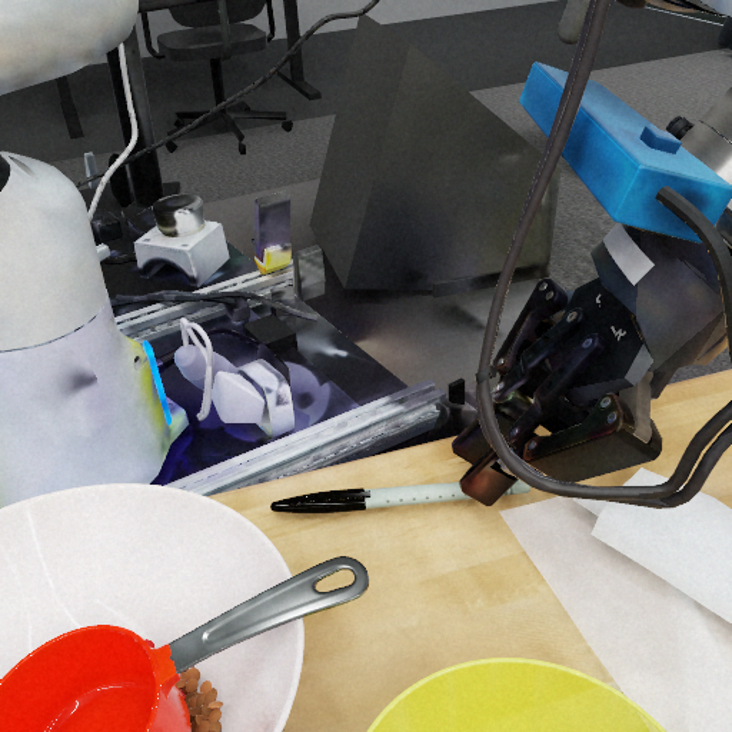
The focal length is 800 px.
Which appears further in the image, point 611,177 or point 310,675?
point 310,675

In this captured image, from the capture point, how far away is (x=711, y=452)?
0.959 feet

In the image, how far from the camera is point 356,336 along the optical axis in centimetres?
235.2

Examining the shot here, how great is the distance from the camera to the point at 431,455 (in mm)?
468

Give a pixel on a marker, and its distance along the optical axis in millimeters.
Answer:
(445, 489), 430 millimeters

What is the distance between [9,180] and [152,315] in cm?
35.0

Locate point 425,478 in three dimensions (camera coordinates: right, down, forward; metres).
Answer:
(0.034, 0.064, 0.452)

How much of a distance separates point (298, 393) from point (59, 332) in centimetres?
25.1

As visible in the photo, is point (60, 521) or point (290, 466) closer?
point (60, 521)

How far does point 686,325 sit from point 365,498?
18.4cm

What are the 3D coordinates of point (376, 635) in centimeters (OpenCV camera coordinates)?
(0.5, 12.4, 36.5)

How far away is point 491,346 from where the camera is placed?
31.9 cm

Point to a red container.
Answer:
(80, 674)

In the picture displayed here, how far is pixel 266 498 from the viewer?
44.5cm

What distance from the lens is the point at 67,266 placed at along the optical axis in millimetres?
496

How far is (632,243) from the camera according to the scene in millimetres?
350

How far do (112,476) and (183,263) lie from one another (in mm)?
367

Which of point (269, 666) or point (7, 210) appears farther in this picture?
point (7, 210)

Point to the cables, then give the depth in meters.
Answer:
(190, 299), 0.793 meters

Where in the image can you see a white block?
(190, 240)

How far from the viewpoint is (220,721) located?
305 mm
